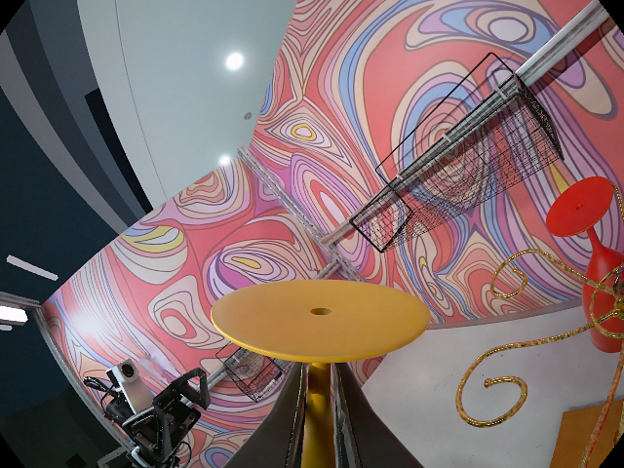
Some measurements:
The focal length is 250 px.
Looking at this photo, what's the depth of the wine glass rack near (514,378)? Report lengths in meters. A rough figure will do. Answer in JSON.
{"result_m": 0.09}
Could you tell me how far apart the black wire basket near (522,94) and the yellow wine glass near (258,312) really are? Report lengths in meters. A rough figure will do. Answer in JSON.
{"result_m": 0.28}
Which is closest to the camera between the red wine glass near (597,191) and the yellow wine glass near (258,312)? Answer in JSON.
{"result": "yellow wine glass"}
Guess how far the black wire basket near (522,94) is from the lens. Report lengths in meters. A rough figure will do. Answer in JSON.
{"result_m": 0.16}
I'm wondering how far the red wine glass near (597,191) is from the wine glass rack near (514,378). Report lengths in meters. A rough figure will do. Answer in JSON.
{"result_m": 0.17}
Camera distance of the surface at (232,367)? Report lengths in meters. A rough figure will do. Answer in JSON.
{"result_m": 0.67}
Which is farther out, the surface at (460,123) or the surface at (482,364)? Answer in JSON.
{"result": "surface at (482,364)"}
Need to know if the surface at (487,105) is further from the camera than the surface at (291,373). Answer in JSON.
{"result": true}
